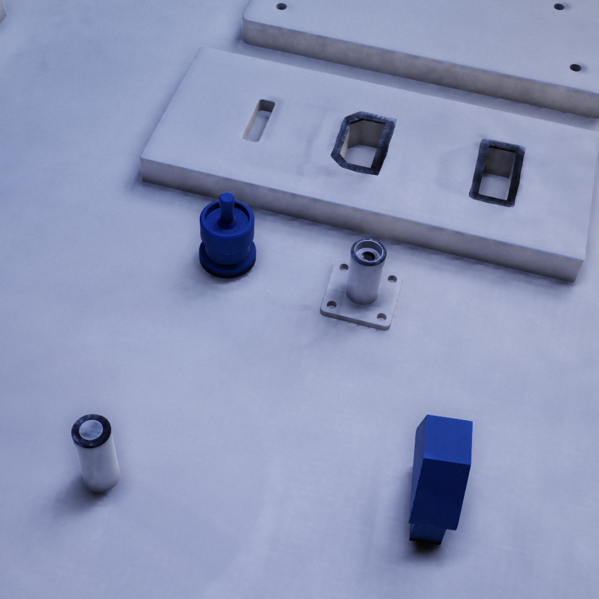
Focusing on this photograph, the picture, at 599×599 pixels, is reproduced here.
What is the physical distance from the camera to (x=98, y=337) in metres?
0.228

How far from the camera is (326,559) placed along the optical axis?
196 mm

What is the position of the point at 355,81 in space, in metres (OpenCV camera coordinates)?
(0.016, -0.062, 0.276)

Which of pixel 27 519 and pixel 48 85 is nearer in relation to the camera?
pixel 27 519

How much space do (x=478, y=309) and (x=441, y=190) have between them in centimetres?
3.4

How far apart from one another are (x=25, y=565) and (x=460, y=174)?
0.470 ft

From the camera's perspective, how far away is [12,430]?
0.693ft

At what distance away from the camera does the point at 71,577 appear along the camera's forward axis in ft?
0.629

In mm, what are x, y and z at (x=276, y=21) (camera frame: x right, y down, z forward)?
(-7, -83, 292)

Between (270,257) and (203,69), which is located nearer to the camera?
(270,257)

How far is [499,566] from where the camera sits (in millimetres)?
197

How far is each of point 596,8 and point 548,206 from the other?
0.091m

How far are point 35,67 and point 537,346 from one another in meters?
0.166

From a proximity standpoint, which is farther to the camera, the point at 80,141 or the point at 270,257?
the point at 80,141

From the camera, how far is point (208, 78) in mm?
274

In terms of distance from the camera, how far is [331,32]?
0.951 feet

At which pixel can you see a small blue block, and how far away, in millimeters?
[444, 455], 182 millimeters

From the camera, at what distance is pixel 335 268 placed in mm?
242
